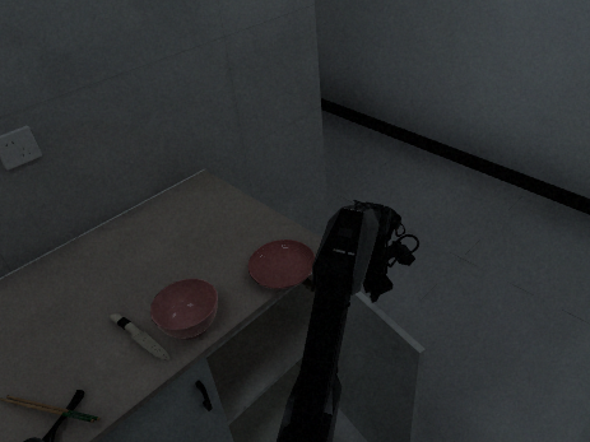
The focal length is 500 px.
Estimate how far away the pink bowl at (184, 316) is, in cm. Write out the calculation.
Real size: about 15.1 cm
Edge pixels: (163, 331), (210, 284)
Apparent size = sqrt((210 - 163)^2 + (331 - 284)^2) = 66 px
Depth = focal length * real size / apparent size = 500 * 15.1 / 66 = 114.4 cm
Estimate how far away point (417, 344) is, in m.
1.111
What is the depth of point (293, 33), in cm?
172.7
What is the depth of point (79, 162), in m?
1.333
